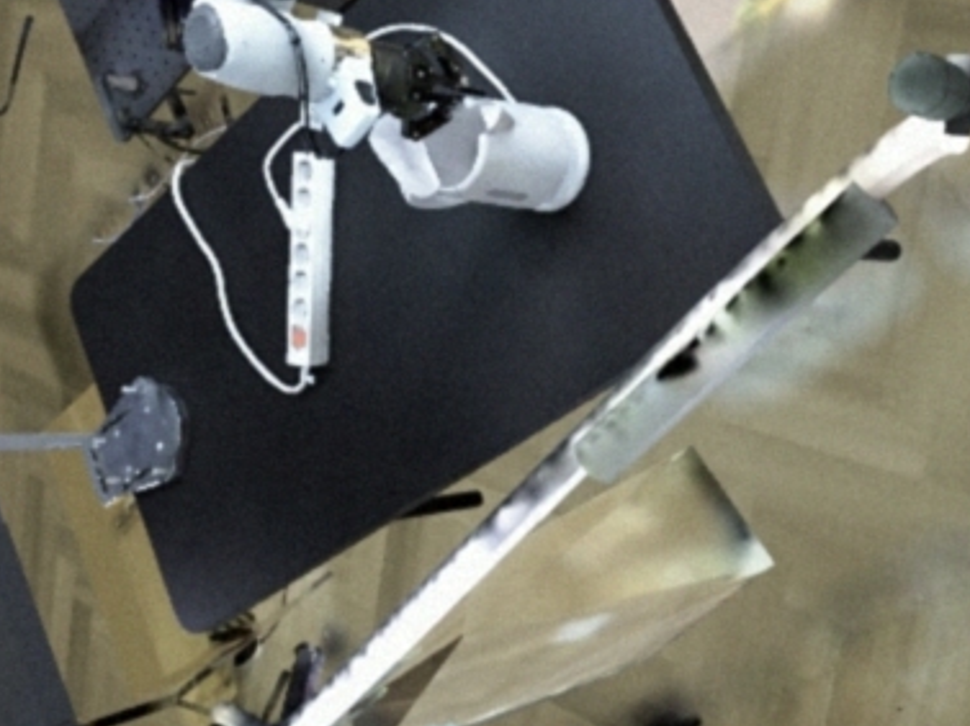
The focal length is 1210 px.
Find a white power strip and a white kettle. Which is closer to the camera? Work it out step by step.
White power strip: at (310, 353), depth ~ 182.5 cm
White kettle: at (497, 132), depth ~ 143.0 cm
Comparison: 143.0 < 182.5
Answer: white kettle
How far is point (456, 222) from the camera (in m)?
1.70
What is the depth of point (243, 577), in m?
1.99
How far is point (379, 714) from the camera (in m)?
1.02
